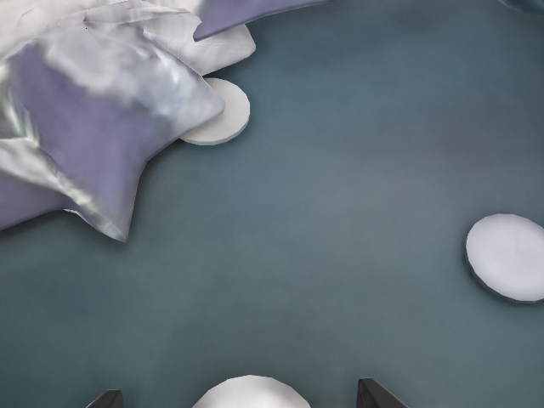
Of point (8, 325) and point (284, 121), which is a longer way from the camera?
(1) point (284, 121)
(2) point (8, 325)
(1)
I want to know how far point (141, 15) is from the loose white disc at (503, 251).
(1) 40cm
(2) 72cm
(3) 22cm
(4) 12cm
(4)
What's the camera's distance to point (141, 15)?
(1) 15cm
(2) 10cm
(1)
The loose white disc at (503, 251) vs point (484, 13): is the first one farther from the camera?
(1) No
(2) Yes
(1)
